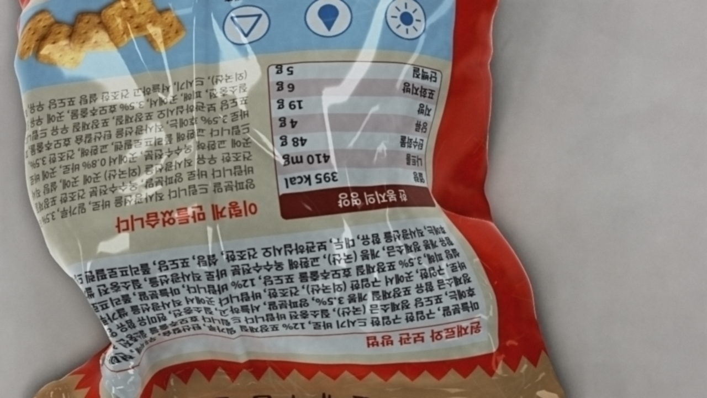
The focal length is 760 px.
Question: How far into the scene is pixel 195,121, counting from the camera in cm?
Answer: Somewhere near 21.2 cm.

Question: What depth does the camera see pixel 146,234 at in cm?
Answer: That's 20.6 cm.

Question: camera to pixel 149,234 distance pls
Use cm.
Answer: 20.6 cm from the camera.

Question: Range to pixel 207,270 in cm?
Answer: The camera is 20.7 cm from pixel 207,270.

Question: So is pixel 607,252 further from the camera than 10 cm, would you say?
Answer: yes

